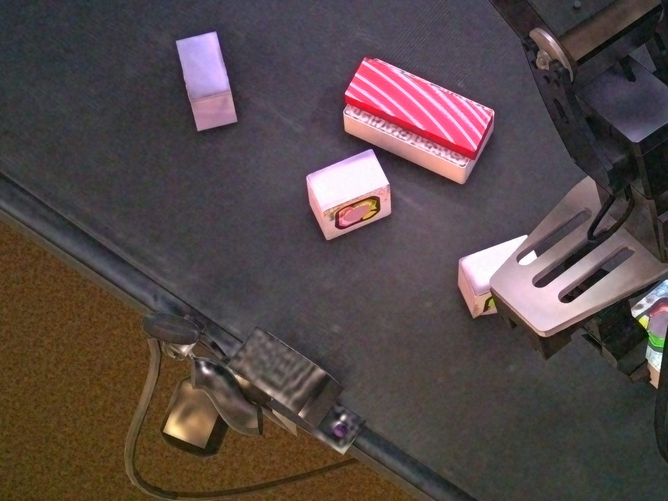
Roughly how far is point [469, 271] from the white sushi slice at [353, 205] in the actual scene? Measure in inches. Round it. Digits only. 3
For this image, determine the depth of point [469, 271]. Measure in inches. Round it. Digits only. 42
What's the spatial distance between point [533, 474] and point [345, 207]? Measure in inches. Round it. Digits only. 6
How far into the scene is the white sushi slice at [353, 205], counting from the camera? Measure in inches. Round it. Digits only. 42
